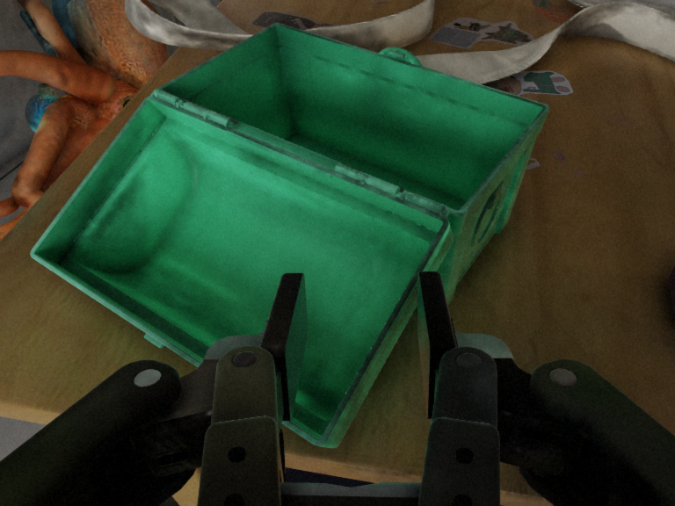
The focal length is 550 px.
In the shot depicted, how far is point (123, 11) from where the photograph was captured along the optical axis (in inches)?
41.48

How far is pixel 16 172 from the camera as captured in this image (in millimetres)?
1168

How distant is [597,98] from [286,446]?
0.889ft

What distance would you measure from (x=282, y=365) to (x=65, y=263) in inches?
5.28

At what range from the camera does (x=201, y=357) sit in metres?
0.18

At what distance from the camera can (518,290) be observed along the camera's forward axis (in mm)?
222

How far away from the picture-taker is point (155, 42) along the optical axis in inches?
43.17

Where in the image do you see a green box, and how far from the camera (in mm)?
[356,181], 178 mm

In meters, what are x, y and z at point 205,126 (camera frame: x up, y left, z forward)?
(0.049, 0.050, 0.214)

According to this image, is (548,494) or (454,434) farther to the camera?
(548,494)

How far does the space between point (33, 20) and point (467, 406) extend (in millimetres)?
1177

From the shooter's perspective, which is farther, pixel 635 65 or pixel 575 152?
pixel 635 65

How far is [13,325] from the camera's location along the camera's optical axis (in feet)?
0.74

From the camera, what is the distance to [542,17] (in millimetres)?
401

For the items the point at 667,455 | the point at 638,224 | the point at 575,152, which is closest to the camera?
the point at 667,455

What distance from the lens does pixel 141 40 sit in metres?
1.07

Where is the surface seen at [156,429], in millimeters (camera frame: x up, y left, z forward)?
(-34, 35, 110)

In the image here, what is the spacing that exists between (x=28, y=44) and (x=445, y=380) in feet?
4.39
